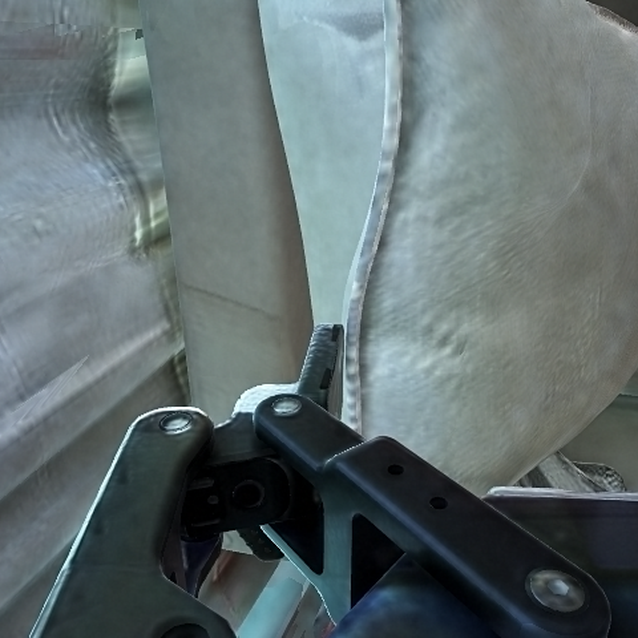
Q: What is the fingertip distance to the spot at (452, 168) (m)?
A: 0.129m
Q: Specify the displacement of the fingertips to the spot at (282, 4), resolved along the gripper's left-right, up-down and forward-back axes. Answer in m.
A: left: 0.098m, up: 0.094m, forward: 0.296m
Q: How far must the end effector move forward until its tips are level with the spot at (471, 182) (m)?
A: 0.132m
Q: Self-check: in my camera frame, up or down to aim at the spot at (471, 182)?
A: up
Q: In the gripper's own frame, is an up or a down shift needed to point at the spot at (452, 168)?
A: up
